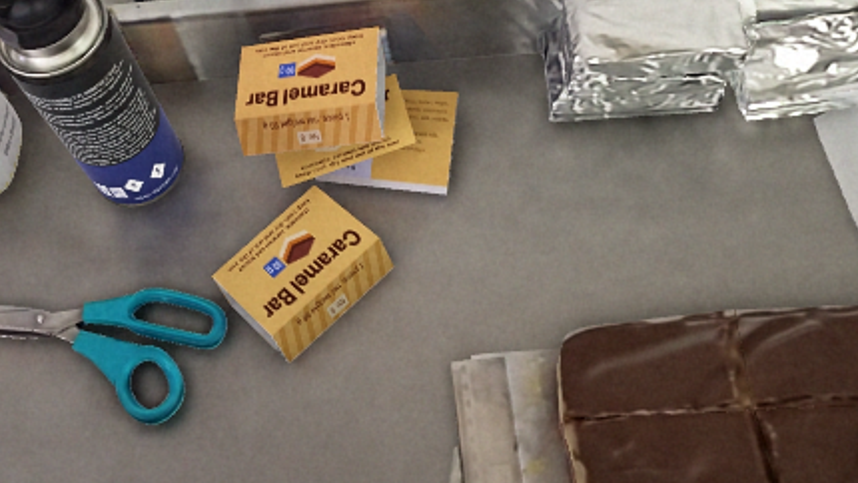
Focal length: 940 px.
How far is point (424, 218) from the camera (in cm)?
63.3
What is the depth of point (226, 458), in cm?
57.9
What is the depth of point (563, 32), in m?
0.635
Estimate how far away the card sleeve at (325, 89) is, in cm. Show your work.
Actual size: about 9.7 cm
Endpoints: (235, 100), (384, 83)
Size in pixels = sqrt((384 - 235)^2 + (100 - 83)^2) = 150 px
Depth = focal length * actual size / size in pixels = 940 * 9.7 / 150 = 60.8 cm
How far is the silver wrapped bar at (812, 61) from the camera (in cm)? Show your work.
Actual size: about 6.2 cm
Endpoints: (807, 20), (820, 111)
Size in pixels = sqrt((820 - 807)^2 + (111 - 20)^2) = 92 px
Depth = focal length * actual size / size in pixels = 940 * 6.2 / 92 = 63.3 cm
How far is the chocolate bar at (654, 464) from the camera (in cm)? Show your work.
Actual size: about 10.3 cm
Endpoints: (571, 468), (767, 460)
Size in pixels = sqrt((767 - 571)^2 + (468 - 460)^2) = 196 px
Depth = focal length * actual size / size in pixels = 940 * 10.3 / 196 = 49.4 cm
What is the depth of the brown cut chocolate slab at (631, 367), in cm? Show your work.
Actual size: about 10.4 cm
Endpoints: (556, 373), (744, 359)
Size in pixels = sqrt((744 - 556)^2 + (373 - 359)^2) = 189 px
Depth = focal length * actual size / size in pixels = 940 * 10.4 / 189 = 51.7 cm
